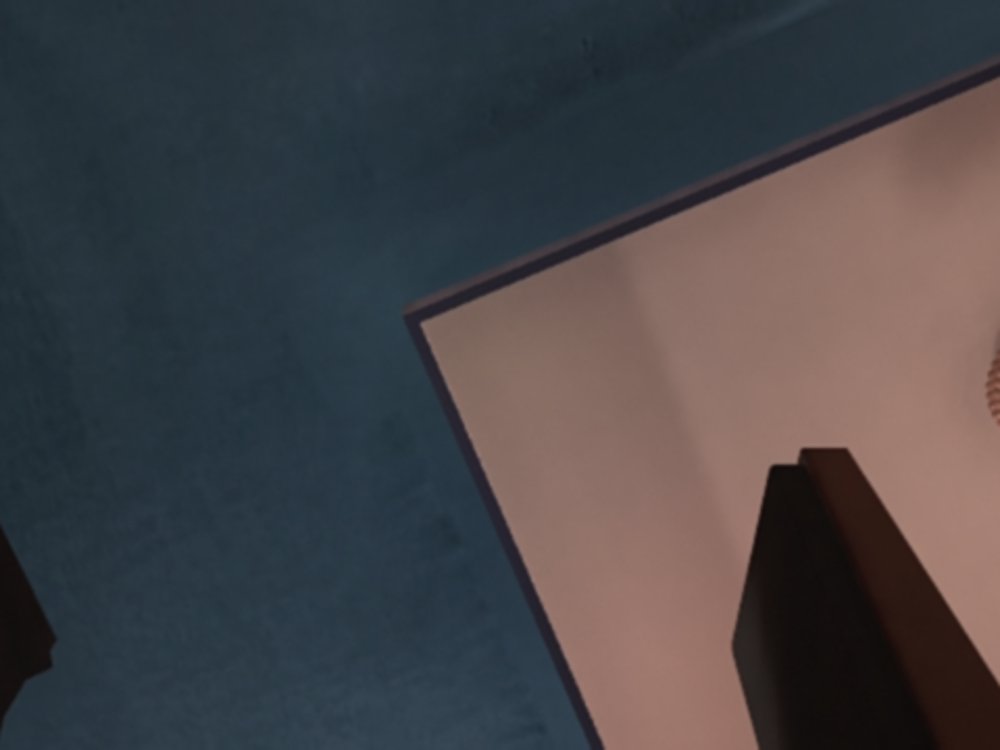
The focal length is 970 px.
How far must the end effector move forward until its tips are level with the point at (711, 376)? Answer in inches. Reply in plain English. Ignoring sideways offset, the point at (711, 376) is ahead of the fingertips along the tool axis by 2 in.
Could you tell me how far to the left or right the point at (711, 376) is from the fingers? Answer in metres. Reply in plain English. For the fingers to line up with the point at (711, 376), the hand should shift 0.05 m to the right.
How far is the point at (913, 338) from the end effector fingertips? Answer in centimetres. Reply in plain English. The separation between the fingertips and the point at (913, 338) measures 10 cm.
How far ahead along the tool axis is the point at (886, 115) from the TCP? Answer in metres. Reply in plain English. Only counting the approach direction, the point at (886, 115) is forward of the fingertip plane by 0.05 m.
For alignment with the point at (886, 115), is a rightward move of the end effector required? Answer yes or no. yes
